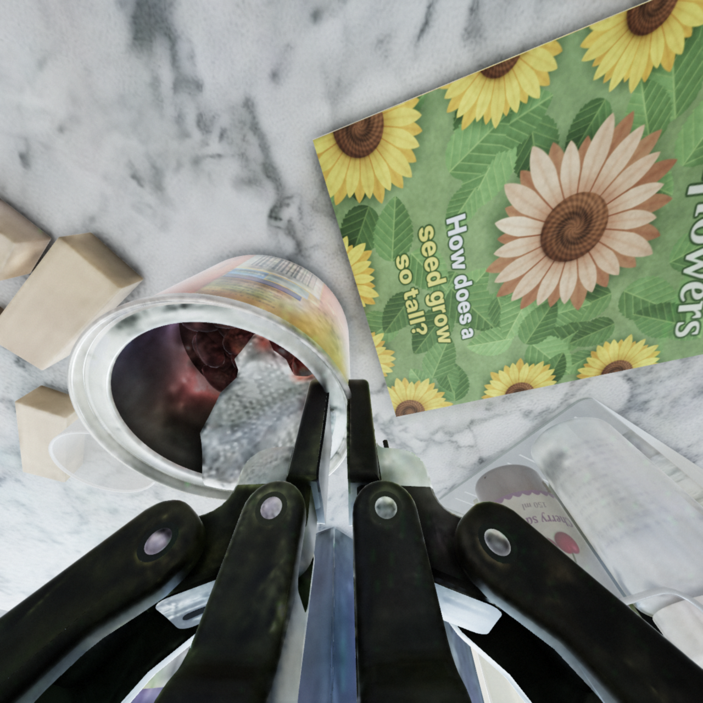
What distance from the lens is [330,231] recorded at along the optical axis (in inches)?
4.45

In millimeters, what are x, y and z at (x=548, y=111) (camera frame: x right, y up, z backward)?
(65, 80, -85)

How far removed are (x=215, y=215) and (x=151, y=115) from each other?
0.035 metres

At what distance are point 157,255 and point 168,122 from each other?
0.169 feet

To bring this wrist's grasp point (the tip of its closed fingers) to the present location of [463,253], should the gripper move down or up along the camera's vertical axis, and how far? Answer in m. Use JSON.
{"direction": "up", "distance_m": 0.058}

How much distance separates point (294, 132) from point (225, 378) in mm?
108

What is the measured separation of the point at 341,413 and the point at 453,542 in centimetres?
4.6

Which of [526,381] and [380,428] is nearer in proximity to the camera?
[526,381]

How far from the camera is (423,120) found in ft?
0.283

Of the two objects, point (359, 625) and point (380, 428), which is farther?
point (380, 428)

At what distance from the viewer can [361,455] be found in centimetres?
6.0

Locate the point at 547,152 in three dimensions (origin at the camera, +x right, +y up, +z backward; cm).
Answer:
(6.9, 7.0, -9.1)

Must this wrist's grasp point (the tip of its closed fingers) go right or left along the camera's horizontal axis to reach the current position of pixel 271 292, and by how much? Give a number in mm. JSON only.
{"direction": "left", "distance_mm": 20}

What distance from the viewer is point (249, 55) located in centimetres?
8.5

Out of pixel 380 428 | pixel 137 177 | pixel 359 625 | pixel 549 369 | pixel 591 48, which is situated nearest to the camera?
pixel 359 625

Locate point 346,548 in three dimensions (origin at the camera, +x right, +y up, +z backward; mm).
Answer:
(-5, -188, -245)

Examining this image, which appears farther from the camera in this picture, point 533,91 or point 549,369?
point 549,369

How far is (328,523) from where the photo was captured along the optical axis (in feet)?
0.800

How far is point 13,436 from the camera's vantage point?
0.181 m

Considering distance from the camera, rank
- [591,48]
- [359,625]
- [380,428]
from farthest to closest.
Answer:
1. [380,428]
2. [591,48]
3. [359,625]

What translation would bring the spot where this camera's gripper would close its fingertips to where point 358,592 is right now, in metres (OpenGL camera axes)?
(0.005, -0.018, 0.055)

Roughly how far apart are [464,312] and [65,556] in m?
0.465

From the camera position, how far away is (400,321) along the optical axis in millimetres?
121

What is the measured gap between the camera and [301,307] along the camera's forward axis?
0.270 ft

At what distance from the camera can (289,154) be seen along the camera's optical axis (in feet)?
0.325

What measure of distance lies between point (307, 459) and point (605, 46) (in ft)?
0.484

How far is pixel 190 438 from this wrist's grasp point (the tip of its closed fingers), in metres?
0.073
